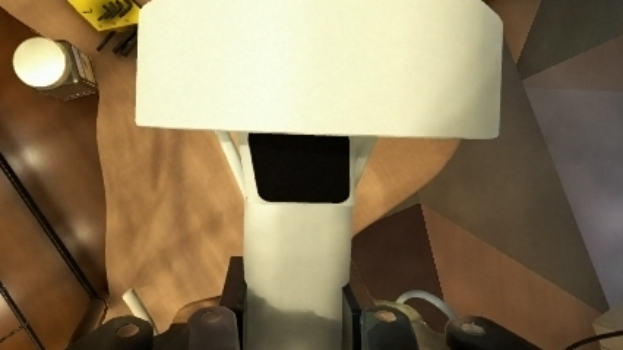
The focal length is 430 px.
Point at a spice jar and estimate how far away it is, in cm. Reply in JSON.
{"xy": [31, 56], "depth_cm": 36.2}
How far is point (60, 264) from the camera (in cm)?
45.0
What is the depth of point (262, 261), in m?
0.12
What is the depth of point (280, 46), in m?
0.07
